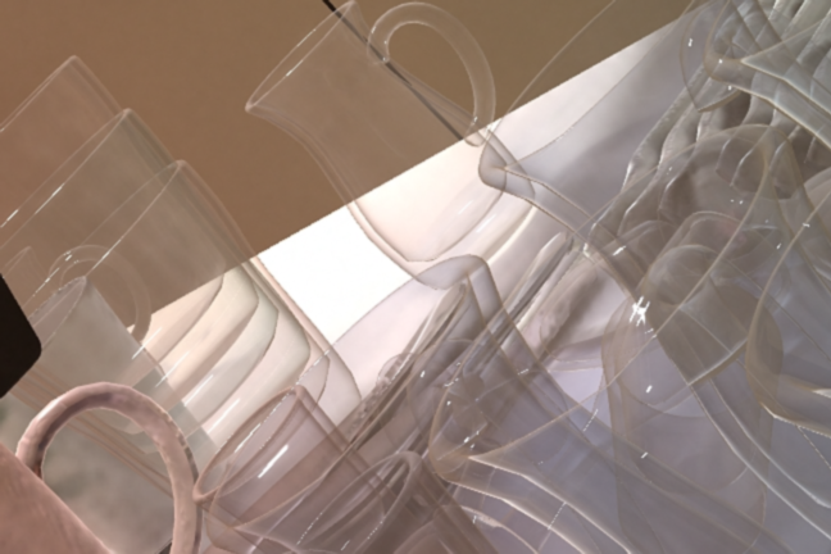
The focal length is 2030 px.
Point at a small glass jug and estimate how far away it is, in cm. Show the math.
Position in the image: (422, 151)
Opposite edges: (315, 28), (514, 233)
Span in the image = √((514 - 315)² + (233 - 28)²) = 286 px
Real span ≈ 9.4 cm
Distance = focal length × real span / span in the image = 2030 × 9.4 / 286 = 66.7 cm
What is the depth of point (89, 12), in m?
2.020
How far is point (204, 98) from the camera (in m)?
2.064
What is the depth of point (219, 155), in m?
2.058
